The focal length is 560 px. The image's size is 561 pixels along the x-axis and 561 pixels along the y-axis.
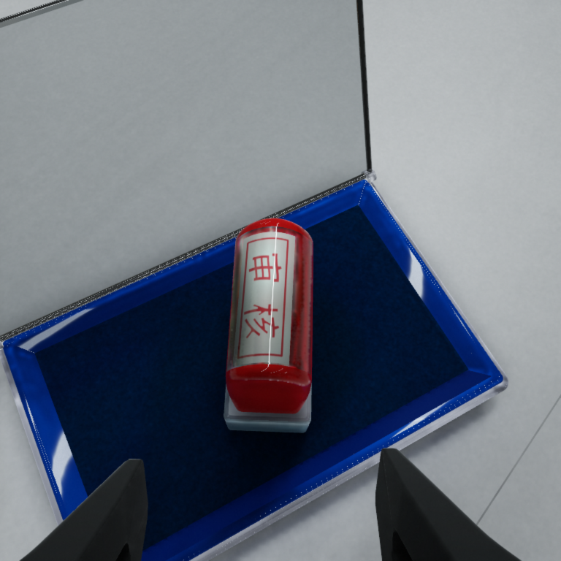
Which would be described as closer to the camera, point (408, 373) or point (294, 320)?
point (294, 320)

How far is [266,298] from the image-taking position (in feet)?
0.409

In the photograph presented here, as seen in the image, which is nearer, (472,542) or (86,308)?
(472,542)

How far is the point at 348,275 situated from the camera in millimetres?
187

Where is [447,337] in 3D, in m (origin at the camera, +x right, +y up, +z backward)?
(0.053, -0.018, -0.179)

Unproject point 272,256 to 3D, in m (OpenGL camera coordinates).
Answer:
(-0.002, 0.005, -0.129)

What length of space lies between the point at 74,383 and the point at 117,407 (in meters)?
0.015

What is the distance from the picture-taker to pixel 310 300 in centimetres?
13.2

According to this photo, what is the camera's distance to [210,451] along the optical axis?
0.164 metres

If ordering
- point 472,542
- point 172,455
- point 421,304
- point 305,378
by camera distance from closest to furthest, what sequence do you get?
point 472,542
point 305,378
point 172,455
point 421,304

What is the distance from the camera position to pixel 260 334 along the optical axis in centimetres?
12.2

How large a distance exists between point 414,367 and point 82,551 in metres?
0.121

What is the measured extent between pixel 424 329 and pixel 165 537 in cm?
9.8

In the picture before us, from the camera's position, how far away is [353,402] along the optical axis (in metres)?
0.170

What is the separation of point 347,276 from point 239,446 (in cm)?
6.4

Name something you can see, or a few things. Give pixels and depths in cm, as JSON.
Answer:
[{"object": "red stamp", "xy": [281, 340], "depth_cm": 12.1}]

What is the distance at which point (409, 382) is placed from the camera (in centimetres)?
17.3

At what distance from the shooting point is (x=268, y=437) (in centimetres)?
16.6
